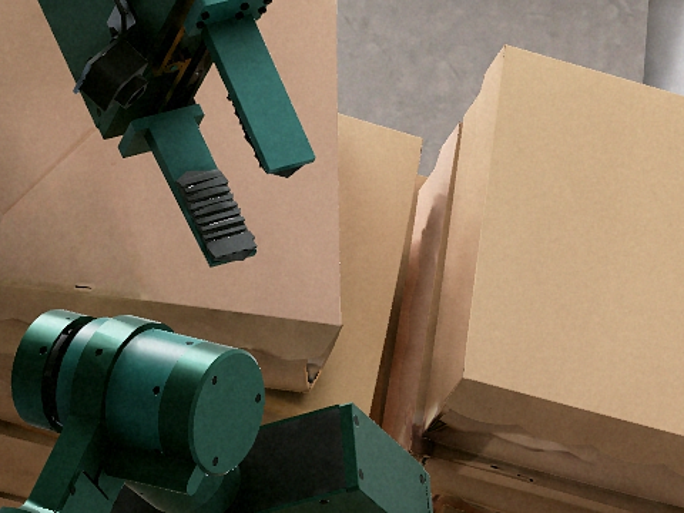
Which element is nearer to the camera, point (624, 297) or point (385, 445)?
point (385, 445)

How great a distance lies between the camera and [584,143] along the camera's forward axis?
196.0 centimetres

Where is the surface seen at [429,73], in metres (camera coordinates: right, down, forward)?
(0.058, -0.120, 2.440)

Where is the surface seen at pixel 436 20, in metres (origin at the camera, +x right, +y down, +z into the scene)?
(0.063, -0.157, 2.463)

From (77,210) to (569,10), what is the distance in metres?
0.74

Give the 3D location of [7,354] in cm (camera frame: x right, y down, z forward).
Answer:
(-16.9, 4.9, 188.0)

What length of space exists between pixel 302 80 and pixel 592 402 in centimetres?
22.4

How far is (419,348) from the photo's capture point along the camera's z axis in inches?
77.44

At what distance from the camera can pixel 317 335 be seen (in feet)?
6.10

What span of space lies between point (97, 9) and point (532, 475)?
1.213 ft

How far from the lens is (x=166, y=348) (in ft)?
5.00

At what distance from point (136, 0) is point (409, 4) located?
2.488ft

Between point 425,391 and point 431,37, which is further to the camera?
point 431,37

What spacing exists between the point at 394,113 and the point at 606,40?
0.18 m

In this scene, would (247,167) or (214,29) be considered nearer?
(214,29)

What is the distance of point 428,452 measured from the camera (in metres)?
1.93

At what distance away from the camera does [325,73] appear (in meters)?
1.93

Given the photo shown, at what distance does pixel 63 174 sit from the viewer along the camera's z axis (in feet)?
6.07

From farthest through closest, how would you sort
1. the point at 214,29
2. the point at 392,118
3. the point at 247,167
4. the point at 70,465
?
the point at 392,118, the point at 247,167, the point at 214,29, the point at 70,465

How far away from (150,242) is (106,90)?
155 mm

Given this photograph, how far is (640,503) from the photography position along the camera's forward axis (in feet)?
6.43

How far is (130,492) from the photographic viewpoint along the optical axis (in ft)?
5.55

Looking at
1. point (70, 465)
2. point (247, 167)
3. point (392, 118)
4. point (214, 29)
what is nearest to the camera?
point (70, 465)
